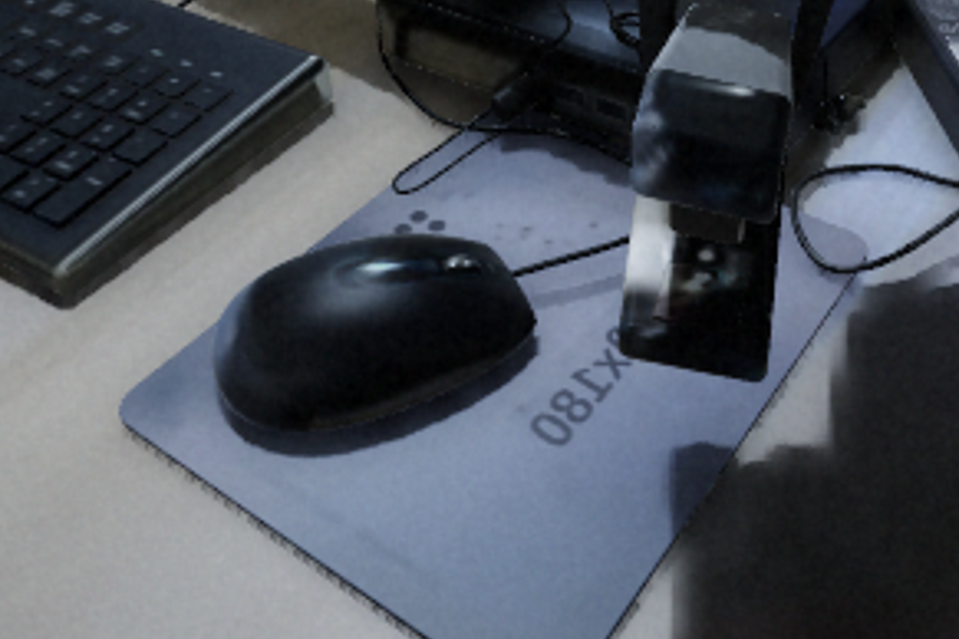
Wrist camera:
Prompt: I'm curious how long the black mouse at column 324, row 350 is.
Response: Looks like 0.101 m.

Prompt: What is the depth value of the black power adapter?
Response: 0.466 m from the camera.

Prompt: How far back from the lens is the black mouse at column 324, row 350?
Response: Looks like 0.320 m.

